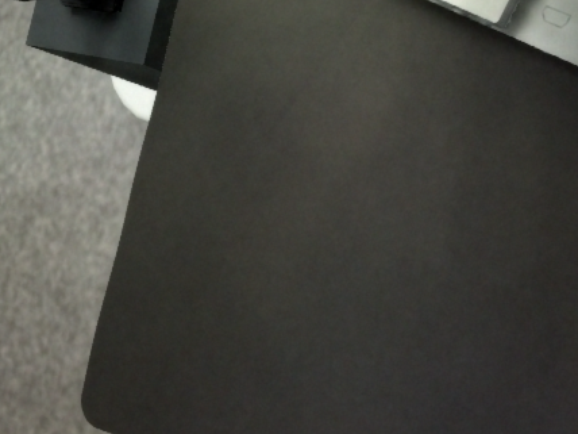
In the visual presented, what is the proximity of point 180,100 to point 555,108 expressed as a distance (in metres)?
0.32

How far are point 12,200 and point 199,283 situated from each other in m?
1.27

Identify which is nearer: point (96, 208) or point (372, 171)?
point (372, 171)

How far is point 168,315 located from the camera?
871mm

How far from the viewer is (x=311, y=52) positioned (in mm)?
832

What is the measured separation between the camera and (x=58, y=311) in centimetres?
195.8

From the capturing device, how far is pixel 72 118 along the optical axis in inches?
78.73

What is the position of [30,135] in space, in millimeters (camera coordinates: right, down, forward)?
(-476, -150, 2048)

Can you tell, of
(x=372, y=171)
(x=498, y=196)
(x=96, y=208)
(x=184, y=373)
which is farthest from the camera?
(x=96, y=208)

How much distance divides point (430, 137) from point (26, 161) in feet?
4.60

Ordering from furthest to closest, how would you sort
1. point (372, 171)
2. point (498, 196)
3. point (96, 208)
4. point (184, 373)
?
point (96, 208) → point (184, 373) → point (372, 171) → point (498, 196)

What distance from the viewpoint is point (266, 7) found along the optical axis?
2.818ft

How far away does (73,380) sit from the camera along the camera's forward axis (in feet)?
6.30

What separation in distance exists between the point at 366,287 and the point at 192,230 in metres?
0.16

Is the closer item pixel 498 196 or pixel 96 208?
pixel 498 196

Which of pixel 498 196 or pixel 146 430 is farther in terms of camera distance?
pixel 146 430

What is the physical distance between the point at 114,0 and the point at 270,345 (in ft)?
1.08

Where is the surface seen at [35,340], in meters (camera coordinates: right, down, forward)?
(-0.449, 0.218, 1.978)

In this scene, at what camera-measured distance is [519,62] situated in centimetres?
74.2

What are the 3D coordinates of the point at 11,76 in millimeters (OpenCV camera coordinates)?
(-522, -265, 2094)

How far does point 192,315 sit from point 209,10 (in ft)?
0.81

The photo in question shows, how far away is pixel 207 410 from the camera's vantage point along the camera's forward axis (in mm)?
841

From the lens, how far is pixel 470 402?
73.1 cm
